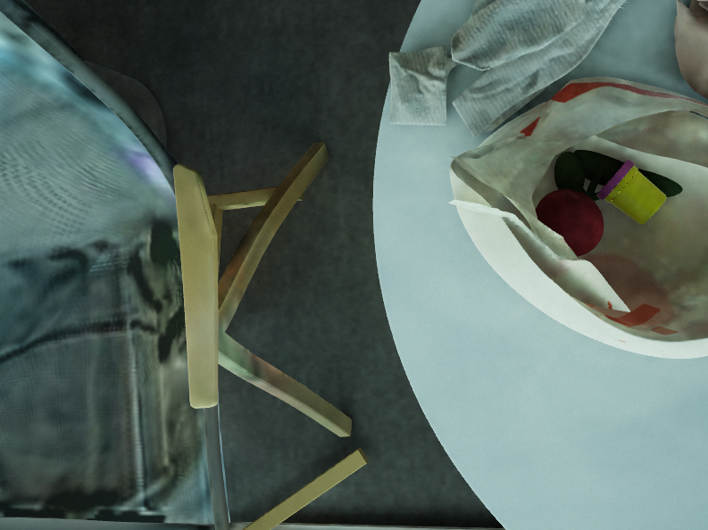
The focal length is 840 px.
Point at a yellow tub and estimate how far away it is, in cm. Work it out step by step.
Pixel: (639, 194)
Edges: (612, 176), (654, 213)
Size in pixels = √((654 − 612)² + (213 − 176)²) = 56 px
Actual size ≈ 5.6 cm
Distance = focal length × actual size ÷ size in pixels = 840 × 5.6 ÷ 56 = 84.0 cm
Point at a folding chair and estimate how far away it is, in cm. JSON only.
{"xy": [12, 153], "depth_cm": 137.3}
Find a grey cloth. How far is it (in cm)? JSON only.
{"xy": [554, 31], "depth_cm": 87.5}
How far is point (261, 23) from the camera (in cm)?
188.9
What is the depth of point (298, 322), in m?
1.826
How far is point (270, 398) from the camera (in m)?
1.839
